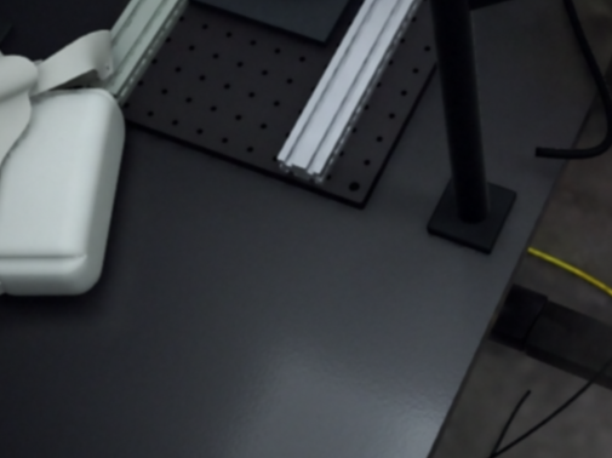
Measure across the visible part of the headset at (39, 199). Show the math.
True size ≈ 19.5 cm
Opposite edges: (39, 60), (39, 295)
Size in pixels = 295 - 60 = 235 px
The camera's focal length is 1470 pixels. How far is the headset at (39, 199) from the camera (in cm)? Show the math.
Distance from the camera = focal length * true size / size in pixels = 1470 * 19.5 / 235 = 122.0 cm
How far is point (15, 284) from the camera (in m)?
1.17
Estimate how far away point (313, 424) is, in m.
1.14
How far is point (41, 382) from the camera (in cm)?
117.5
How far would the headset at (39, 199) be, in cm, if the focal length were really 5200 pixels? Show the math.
Distance from the camera = focal length * true size / size in pixels = 5200 * 19.5 / 235 = 431.5 cm
